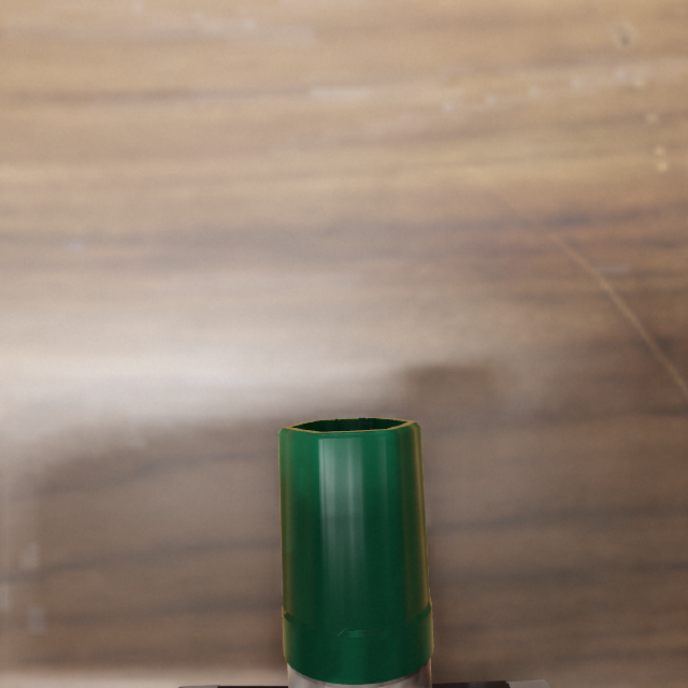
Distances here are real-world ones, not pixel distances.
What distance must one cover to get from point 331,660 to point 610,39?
0.110 metres

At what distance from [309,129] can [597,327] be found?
0.062m

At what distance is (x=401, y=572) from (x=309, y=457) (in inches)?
0.62

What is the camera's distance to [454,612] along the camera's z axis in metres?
0.109

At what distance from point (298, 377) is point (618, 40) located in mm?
82

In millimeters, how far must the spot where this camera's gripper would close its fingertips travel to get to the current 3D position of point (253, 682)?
35

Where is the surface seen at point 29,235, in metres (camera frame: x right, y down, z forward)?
(-0.056, -0.019, 0.112)

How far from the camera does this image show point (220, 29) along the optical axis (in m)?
0.112

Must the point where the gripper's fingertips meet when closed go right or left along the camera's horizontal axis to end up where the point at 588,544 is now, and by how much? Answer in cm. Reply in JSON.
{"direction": "right", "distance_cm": 4.0}

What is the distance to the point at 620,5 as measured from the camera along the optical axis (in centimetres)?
11.1

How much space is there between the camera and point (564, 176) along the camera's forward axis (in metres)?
0.110

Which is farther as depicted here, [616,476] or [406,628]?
[616,476]

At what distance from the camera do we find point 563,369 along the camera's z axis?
0.110 m

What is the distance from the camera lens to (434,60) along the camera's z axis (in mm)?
111

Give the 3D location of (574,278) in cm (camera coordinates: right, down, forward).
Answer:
(4.1, -1.1, 11.0)

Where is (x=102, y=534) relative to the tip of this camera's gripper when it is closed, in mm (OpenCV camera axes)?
(-45, -17, 30)

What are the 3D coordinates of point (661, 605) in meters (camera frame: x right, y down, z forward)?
(0.055, 0.045, 0.108)

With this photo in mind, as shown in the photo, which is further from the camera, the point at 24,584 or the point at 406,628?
the point at 24,584

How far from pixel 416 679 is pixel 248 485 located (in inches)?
1.98

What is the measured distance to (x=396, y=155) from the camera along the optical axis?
111mm

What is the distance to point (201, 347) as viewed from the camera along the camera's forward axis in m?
0.111

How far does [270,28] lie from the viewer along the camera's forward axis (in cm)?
11.2
